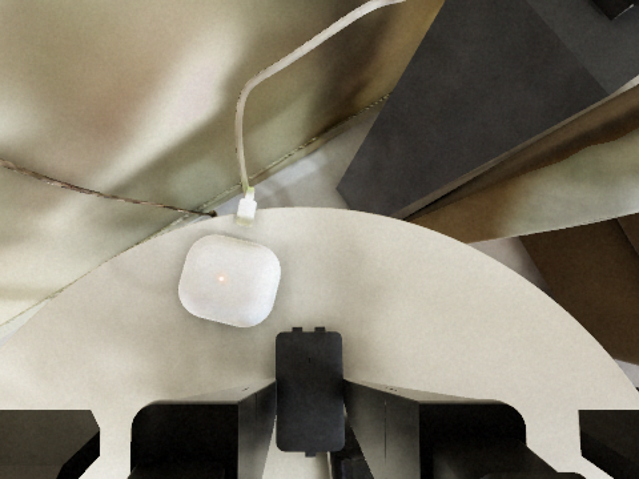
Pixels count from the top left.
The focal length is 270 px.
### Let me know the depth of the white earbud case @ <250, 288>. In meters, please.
approx. 0.140 m

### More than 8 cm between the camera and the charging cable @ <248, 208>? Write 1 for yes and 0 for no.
1

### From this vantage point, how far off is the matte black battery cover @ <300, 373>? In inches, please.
approx. 5.5 in

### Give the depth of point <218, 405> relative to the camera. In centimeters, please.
approx. 7.0 cm

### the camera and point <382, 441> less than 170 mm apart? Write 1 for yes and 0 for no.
1

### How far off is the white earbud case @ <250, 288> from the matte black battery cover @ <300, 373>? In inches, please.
approx. 2.0 in

